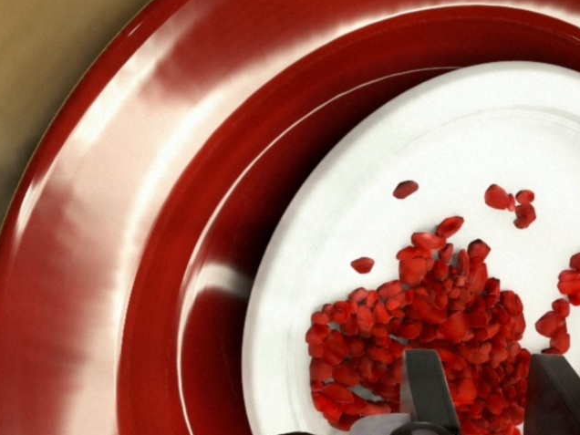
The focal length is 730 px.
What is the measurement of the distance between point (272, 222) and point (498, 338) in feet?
0.262

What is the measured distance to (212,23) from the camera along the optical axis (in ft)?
0.537

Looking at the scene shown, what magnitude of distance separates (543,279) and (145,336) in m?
0.127

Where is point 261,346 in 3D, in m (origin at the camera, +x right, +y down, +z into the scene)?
(-0.007, 0.033, 0.192)

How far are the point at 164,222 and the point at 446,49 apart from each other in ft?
0.298

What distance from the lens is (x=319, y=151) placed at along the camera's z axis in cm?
20.2

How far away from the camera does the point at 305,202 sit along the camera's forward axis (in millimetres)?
185

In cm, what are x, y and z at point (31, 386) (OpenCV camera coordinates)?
(-6.0, 3.9, 17.2)

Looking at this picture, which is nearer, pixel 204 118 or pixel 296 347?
pixel 204 118

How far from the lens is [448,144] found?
209 mm

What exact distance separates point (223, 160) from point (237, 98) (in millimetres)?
19

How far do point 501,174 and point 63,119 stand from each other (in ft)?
0.419

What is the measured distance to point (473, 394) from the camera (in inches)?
8.63

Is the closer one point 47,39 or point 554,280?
point 47,39

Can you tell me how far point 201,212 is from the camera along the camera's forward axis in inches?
7.60

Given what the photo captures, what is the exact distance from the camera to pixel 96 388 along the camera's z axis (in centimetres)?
18.2

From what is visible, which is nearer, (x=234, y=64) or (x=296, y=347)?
(x=234, y=64)

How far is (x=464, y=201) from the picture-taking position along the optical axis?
217mm

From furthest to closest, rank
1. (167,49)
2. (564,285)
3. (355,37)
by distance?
(564,285), (355,37), (167,49)

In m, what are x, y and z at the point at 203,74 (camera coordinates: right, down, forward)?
(-0.020, -0.033, 0.169)

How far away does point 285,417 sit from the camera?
0.200 metres

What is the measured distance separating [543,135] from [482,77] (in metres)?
0.035

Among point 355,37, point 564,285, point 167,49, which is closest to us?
point 167,49
